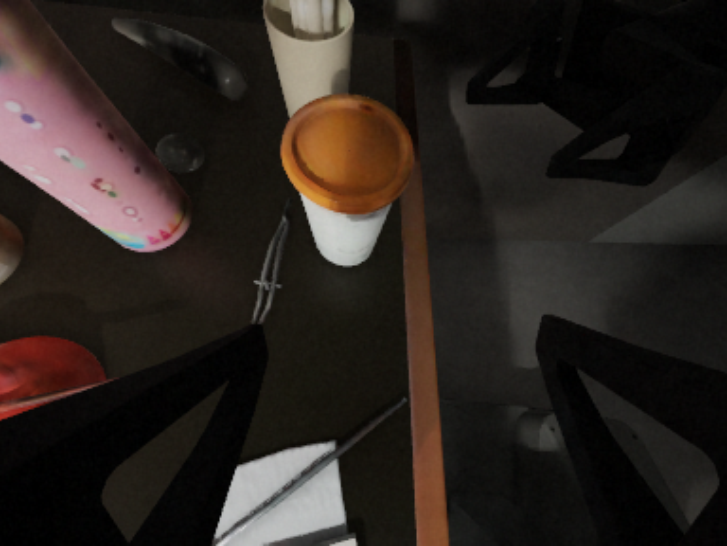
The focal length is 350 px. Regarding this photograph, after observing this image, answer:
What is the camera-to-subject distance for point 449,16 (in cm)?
48.4

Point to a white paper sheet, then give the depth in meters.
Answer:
(320, 512), 0.251 meters

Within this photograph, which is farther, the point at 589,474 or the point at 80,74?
the point at 80,74

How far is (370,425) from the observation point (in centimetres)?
26.3

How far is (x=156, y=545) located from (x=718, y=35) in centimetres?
34.8

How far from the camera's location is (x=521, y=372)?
1052 millimetres

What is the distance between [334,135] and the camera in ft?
0.697

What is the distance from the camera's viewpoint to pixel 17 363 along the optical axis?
23.9 centimetres

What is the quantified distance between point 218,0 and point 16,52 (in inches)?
16.80

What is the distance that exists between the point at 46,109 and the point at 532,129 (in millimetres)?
750

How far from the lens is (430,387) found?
282 millimetres

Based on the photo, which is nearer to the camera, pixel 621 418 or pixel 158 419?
pixel 158 419

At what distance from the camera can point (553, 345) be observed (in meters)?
0.096

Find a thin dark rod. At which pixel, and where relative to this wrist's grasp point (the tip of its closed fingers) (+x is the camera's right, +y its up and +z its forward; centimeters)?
(254,516), offset (-8.5, -14.5, 13.1)

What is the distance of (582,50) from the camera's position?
234 millimetres

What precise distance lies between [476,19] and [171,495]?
61.7cm

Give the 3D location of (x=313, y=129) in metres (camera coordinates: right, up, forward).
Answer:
(-0.028, 0.086, 0.213)

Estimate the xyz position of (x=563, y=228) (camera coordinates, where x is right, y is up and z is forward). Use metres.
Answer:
(0.691, 0.152, 1.114)

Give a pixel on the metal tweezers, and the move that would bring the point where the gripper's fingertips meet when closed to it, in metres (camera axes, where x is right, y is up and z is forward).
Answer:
(273, 245), offset (-0.089, 0.044, 0.199)

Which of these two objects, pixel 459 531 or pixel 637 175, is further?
pixel 459 531
